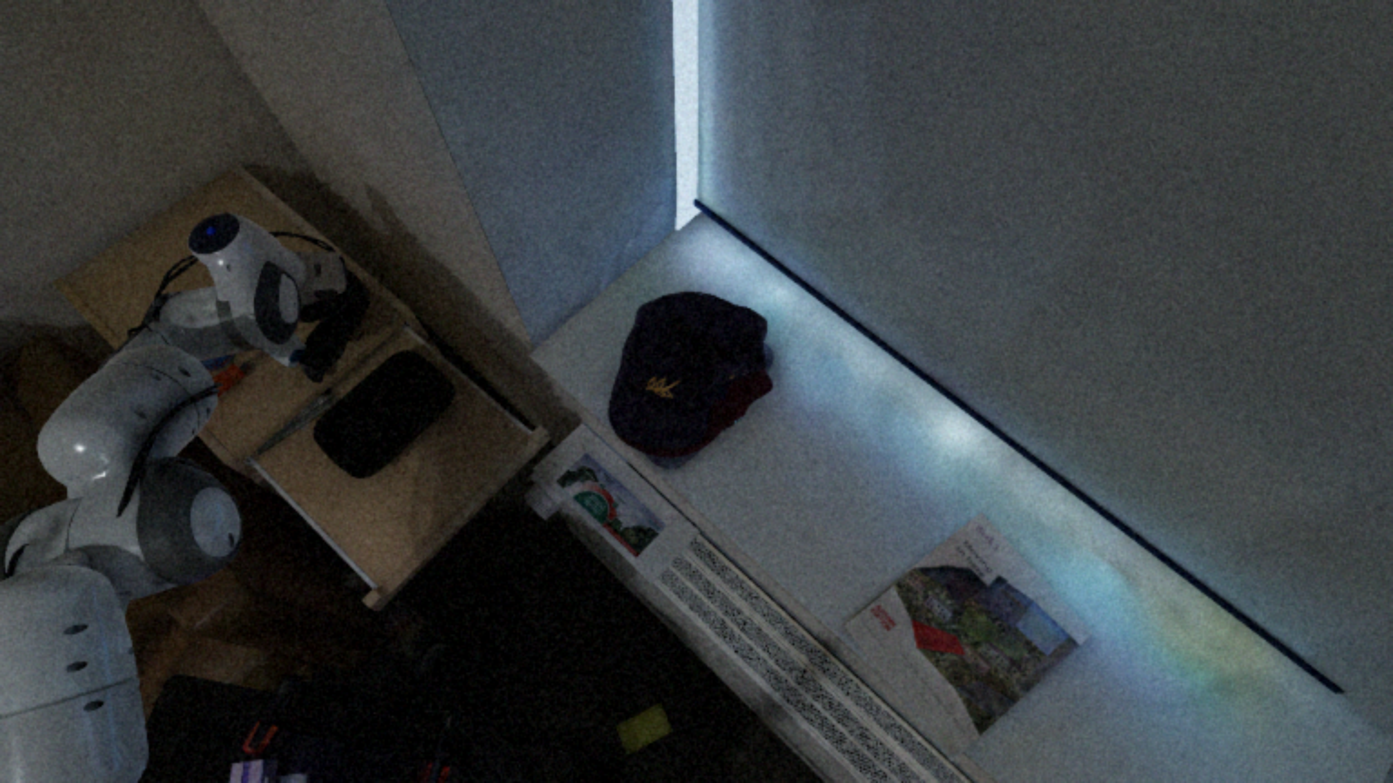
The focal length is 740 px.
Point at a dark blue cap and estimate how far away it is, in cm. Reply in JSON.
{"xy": [675, 341], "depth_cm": 109.6}
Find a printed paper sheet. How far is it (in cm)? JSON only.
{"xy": [916, 629], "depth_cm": 104.7}
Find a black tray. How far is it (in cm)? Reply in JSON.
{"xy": [361, 421], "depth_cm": 128.1}
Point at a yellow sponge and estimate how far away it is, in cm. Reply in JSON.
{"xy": [648, 729], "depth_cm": 168.6}
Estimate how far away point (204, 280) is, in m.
1.368
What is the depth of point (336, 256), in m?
1.121
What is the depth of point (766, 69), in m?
0.962
